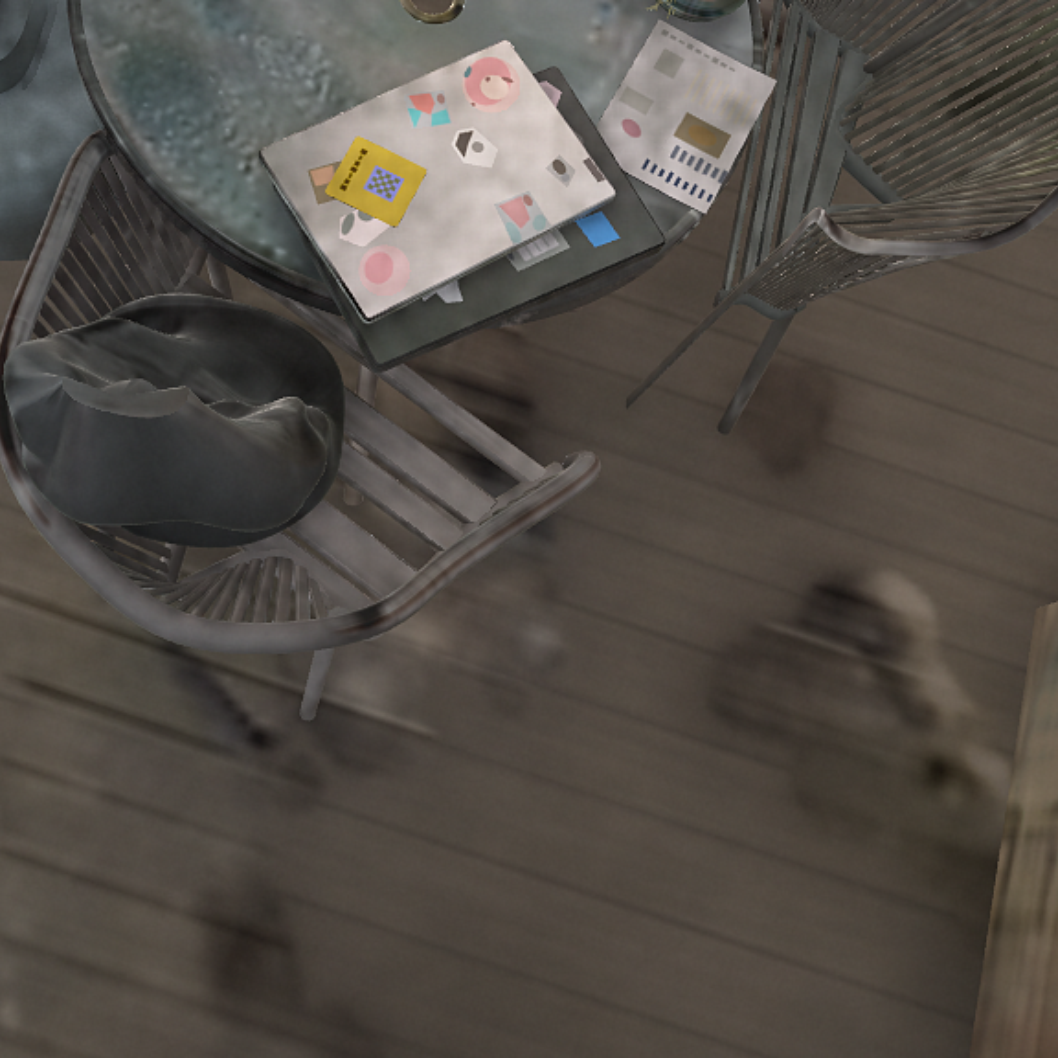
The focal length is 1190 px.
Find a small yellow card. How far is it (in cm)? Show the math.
Location: (388, 186)
Opposite edges: (339, 163), (412, 200)
Size in pixels = sqrt((412 - 339)^2 + (200 - 163)^2) = 82 px
Actual size: about 8.4 cm
Depth = focal length * actual size / size in pixels = 1190 * 8.4 / 82 = 121.9 cm
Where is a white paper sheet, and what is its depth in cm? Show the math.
Location: (686, 142)
Opposite edges: (621, 84), (741, 148)
Size in pixels = sqrt((741 - 621)^2 + (148 - 84)^2) = 136 px
Actual size: about 15.3 cm
Depth = focal length * actual size / size in pixels = 1190 * 15.3 / 136 = 133.9 cm
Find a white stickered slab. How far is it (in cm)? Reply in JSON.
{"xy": [474, 186], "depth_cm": 122.9}
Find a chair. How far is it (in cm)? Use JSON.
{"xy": [779, 296], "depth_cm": 156.0}
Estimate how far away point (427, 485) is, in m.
1.487
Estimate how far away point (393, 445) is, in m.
1.497
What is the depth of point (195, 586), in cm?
132.1
